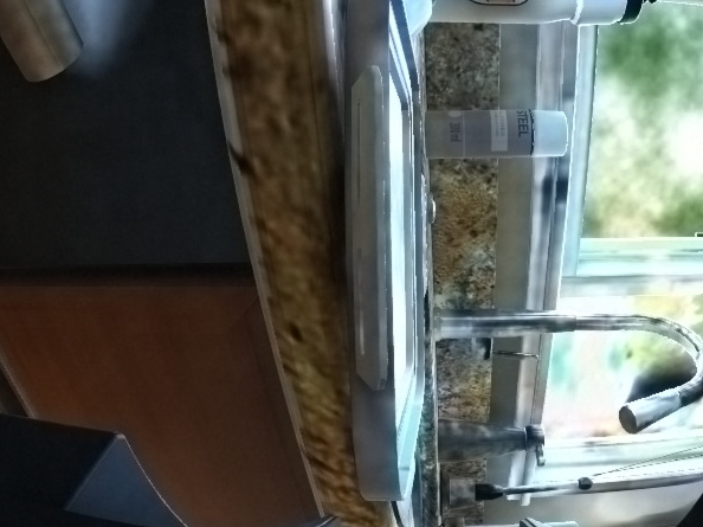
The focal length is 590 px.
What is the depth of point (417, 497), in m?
1.017
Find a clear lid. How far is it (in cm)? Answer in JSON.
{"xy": [374, 232], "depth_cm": 12.6}
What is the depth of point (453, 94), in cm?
76.9
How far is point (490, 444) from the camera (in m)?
1.035
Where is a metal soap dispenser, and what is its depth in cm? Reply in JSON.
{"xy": [456, 436], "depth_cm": 103.4}
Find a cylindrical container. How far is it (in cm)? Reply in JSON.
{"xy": [510, 141], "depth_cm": 69.7}
